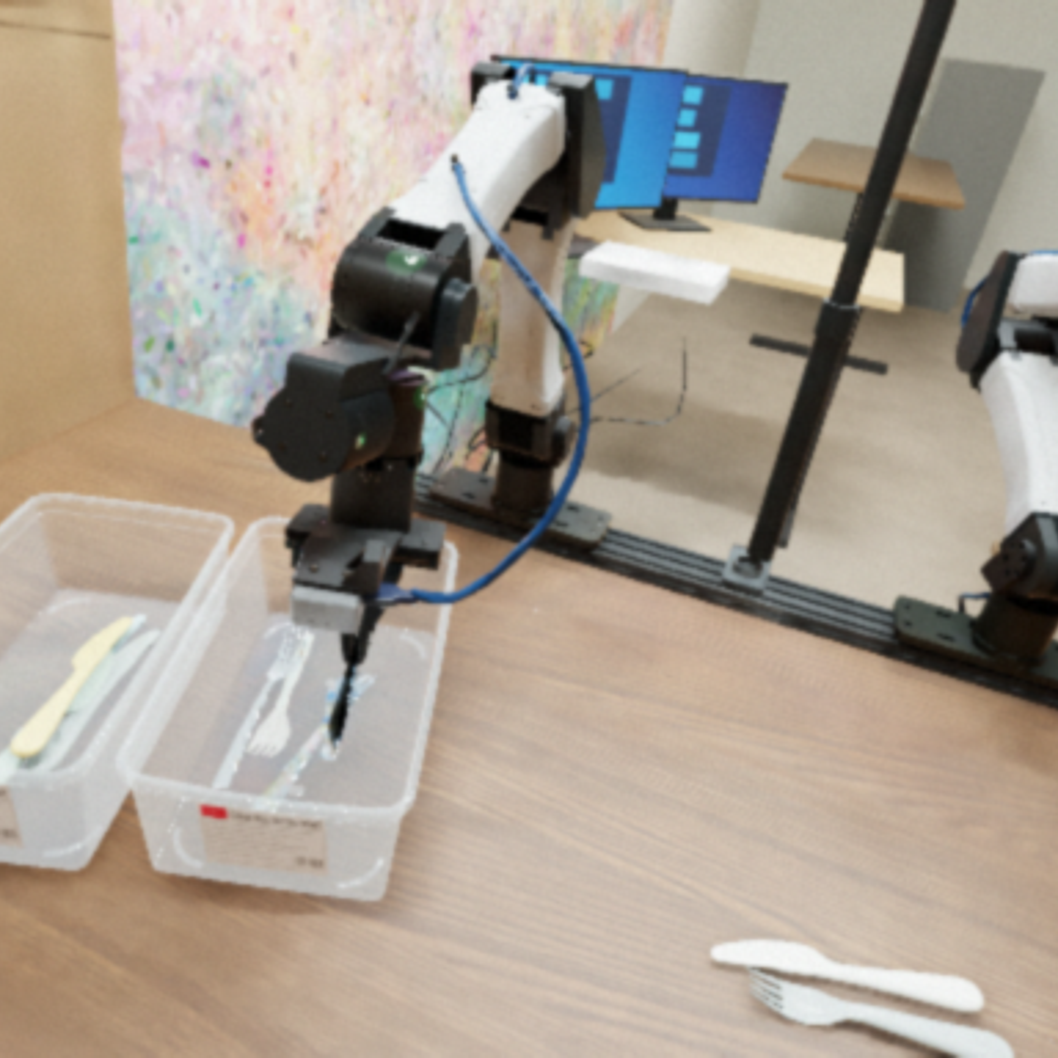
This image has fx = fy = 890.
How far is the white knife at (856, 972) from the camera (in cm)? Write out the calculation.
Real size ≈ 16.6 cm
Edges: (720, 945), (983, 998)
Size in the image = √((983 − 720)² + (998 − 945)²) = 268 px
Depth = focal length × real size ÷ size in the image = 890 × 16.6 ÷ 268 = 55.1 cm
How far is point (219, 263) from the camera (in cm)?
129.1
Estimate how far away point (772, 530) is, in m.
0.889
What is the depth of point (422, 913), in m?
0.582
